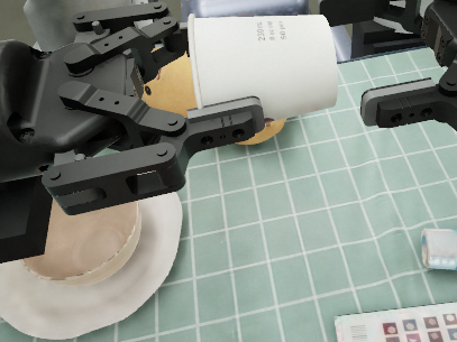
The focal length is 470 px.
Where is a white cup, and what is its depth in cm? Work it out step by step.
Location: (294, 70)
Opposite edges: (191, 68), (336, 69)
Apparent size = √((336 − 191)² + (69 − 68)²) = 145 px
True size ≈ 7.6 cm
Depth = focal length × true size ÷ apparent size = 470 × 7.6 ÷ 145 = 24.6 cm
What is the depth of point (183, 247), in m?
0.51
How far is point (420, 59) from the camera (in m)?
0.70
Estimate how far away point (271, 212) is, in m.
0.54
